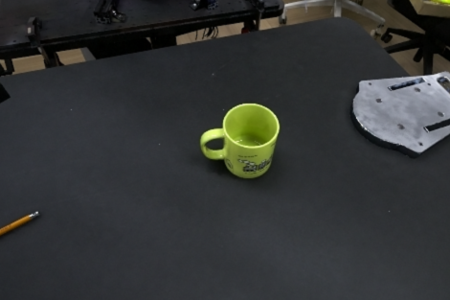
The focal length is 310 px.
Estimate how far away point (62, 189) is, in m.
0.482
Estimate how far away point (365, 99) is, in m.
0.627
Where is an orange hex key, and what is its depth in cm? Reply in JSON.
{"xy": [28, 219], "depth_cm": 44.4}
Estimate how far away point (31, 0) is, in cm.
74.3
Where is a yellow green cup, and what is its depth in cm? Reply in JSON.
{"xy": [253, 140], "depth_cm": 55.8}
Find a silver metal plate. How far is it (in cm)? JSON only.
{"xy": [411, 104], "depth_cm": 62.6}
